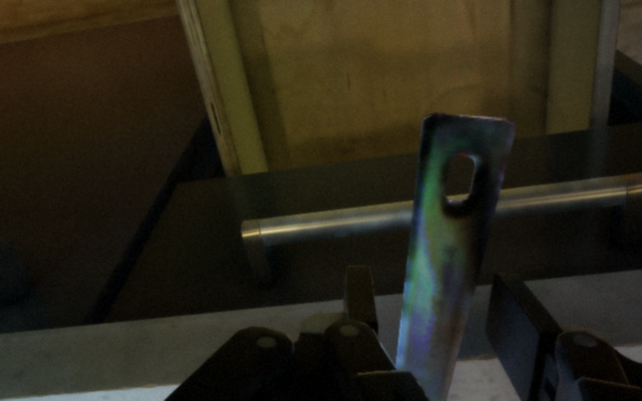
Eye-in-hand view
please estimate depth for the point at (x=522, y=348)
[millimetres] Leave out the unit. 141
camera to the point at (x=507, y=378) distance pls
[millimetres] Leave out the unit. 182
Range to the point at (x=534, y=80) in millimetres? Leave out the unit. 444
